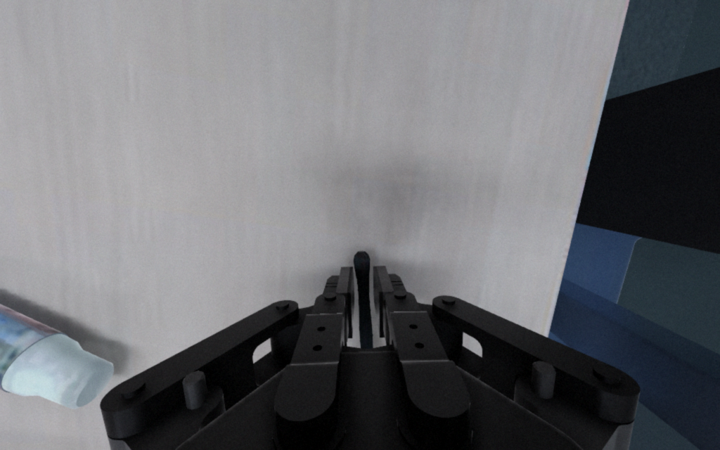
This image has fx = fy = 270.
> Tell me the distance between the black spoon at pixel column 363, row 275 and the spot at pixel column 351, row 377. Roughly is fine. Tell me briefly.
About 8 centimetres.
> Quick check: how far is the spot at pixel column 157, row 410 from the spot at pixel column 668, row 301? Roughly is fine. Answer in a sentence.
They're about 146 centimetres apart.
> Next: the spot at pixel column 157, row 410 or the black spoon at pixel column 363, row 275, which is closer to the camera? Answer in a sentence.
The spot at pixel column 157, row 410 is closest.
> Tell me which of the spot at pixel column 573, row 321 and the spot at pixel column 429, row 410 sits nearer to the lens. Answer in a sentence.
The spot at pixel column 429, row 410 is nearer.
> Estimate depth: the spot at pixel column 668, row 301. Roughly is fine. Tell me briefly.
Somewhere near 96 centimetres.
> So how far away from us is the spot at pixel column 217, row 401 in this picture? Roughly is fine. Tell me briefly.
Somewhere near 7 centimetres.
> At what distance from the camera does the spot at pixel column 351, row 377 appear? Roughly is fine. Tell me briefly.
Around 7 centimetres.
